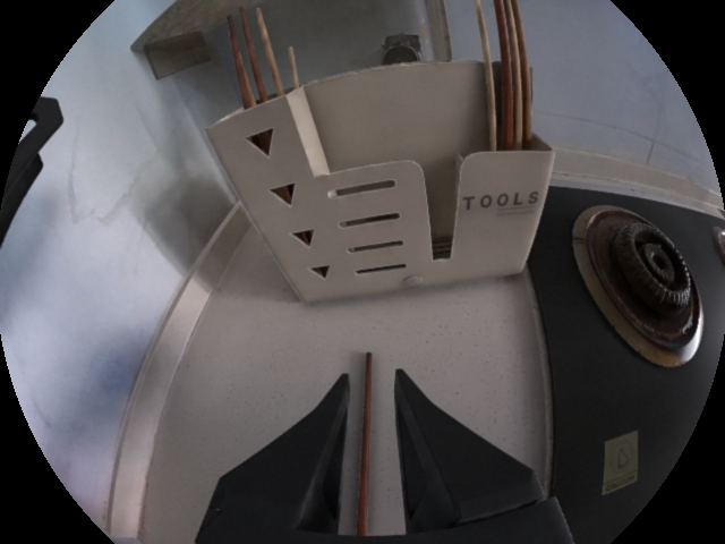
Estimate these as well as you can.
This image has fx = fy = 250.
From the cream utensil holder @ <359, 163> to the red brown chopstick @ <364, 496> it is 23.6 cm.
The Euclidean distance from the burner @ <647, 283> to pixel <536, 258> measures 12.7 cm.
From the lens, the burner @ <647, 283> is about 12.7 cm away.
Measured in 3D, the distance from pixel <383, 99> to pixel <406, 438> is 18.7 cm.
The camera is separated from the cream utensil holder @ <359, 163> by 17.8 cm.
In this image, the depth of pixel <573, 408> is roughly 11.9 cm.
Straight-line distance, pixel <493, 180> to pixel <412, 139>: 6.4 cm.
